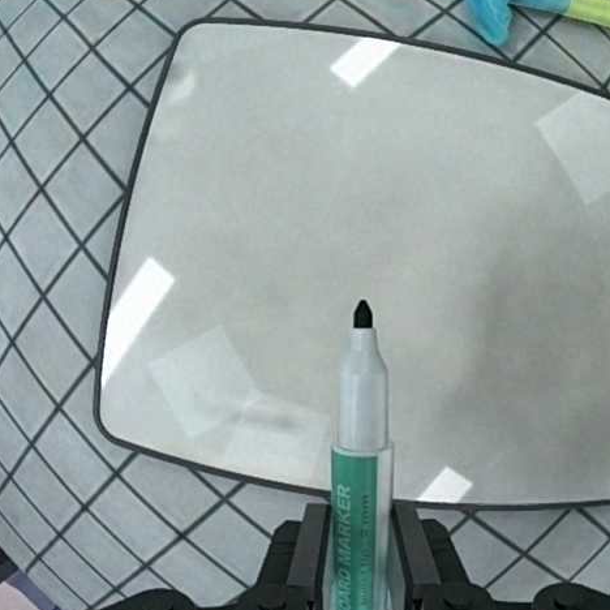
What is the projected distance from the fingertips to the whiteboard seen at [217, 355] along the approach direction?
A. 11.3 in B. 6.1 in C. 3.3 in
C
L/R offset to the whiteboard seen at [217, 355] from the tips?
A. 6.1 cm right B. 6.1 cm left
B
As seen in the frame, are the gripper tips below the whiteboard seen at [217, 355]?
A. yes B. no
A
